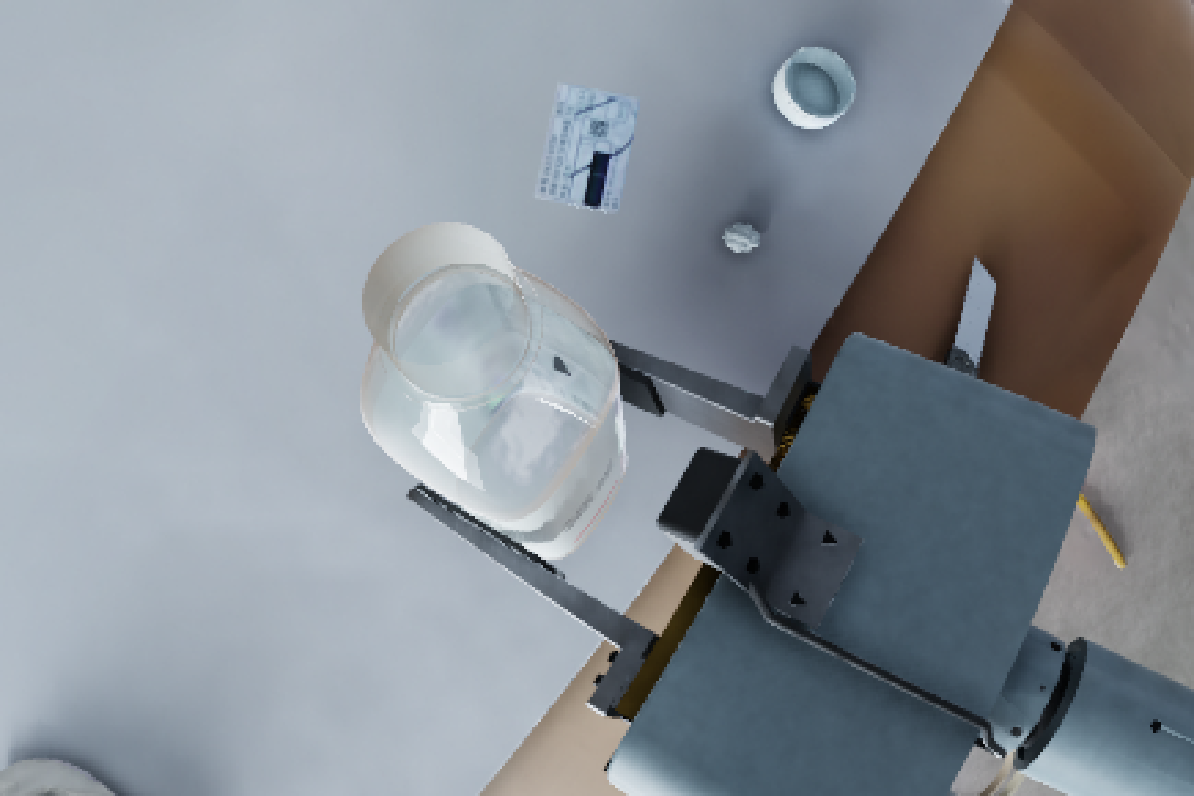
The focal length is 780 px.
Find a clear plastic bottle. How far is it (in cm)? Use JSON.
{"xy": [511, 380], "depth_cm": 17.2}
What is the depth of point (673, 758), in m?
0.184
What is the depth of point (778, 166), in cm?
36.3
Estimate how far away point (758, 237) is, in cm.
35.7
